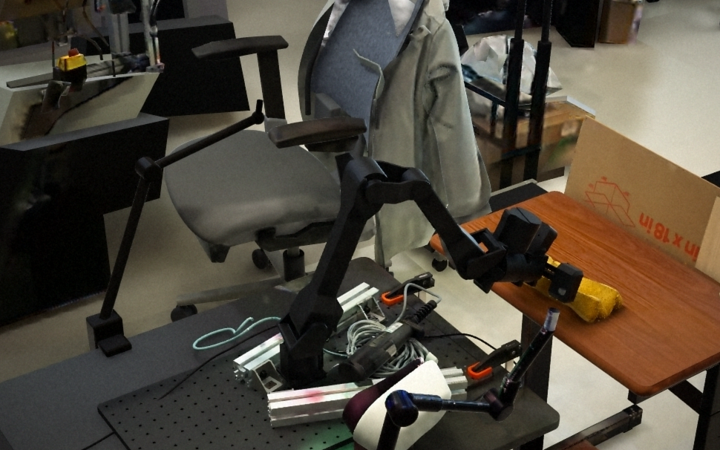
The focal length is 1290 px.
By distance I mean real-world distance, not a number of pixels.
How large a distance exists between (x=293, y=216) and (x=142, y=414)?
985mm

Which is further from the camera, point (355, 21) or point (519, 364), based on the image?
point (355, 21)

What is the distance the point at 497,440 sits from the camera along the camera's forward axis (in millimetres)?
2101

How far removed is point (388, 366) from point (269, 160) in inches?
45.33

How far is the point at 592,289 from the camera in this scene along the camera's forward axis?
233.5 cm

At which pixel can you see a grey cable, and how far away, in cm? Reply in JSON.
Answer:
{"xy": [352, 344], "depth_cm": 225.1}

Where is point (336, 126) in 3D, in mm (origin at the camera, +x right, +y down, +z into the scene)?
(-53, -222, 2925)

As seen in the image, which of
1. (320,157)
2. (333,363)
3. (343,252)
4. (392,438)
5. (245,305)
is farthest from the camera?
(320,157)

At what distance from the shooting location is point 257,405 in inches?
84.92

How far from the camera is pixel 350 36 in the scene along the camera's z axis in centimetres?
328.1

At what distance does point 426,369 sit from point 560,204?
0.79m

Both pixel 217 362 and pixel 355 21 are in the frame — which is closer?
pixel 217 362

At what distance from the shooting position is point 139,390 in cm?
218.7

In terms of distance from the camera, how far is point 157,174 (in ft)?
7.66

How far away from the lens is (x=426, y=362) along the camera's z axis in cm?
201.2

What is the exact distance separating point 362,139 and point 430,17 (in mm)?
428

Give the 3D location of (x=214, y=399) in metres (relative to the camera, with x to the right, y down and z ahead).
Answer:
(-0.243, 0.293, 2.168)

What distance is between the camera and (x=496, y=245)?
2.16 meters
